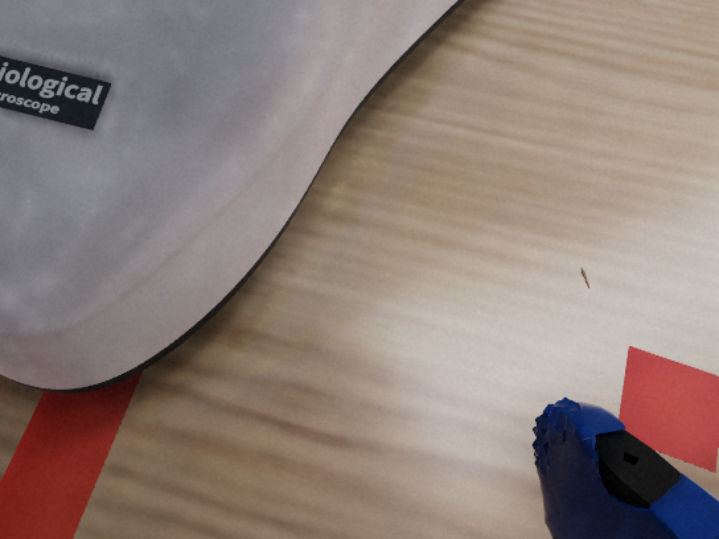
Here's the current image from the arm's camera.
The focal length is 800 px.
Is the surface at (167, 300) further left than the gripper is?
yes

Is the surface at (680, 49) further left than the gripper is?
no

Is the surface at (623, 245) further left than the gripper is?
no

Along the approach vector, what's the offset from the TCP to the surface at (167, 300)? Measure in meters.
Close to 0.023 meters.

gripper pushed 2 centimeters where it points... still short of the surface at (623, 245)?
yes

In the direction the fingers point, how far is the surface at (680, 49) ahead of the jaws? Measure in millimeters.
I'd say 109 millimeters.

